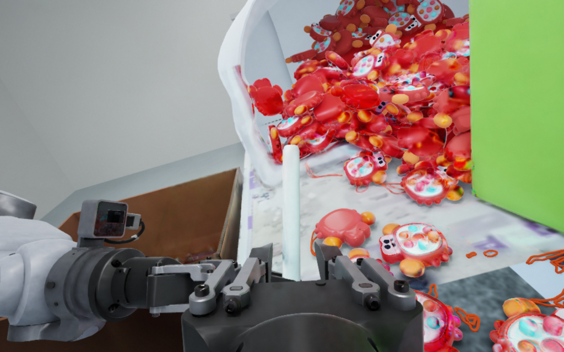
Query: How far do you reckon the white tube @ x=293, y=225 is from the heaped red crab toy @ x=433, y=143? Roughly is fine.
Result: The real-world distance between the white tube @ x=293, y=225 and the heaped red crab toy @ x=433, y=143 is approximately 47 cm.
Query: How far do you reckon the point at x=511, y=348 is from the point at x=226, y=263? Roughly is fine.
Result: The real-world distance between the point at x=511, y=348 and the point at x=226, y=263 is approximately 32 cm.
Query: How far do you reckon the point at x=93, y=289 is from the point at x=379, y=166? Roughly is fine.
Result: The real-world distance between the point at x=93, y=289 and the point at x=379, y=166 is approximately 57 cm.
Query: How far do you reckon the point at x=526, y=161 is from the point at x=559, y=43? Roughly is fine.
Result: The real-world distance between the point at x=526, y=161 and the point at x=559, y=43 is approximately 16 cm.
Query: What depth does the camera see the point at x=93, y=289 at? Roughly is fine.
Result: Along the camera's viewing axis, the point at x=93, y=289 is 27 cm out.
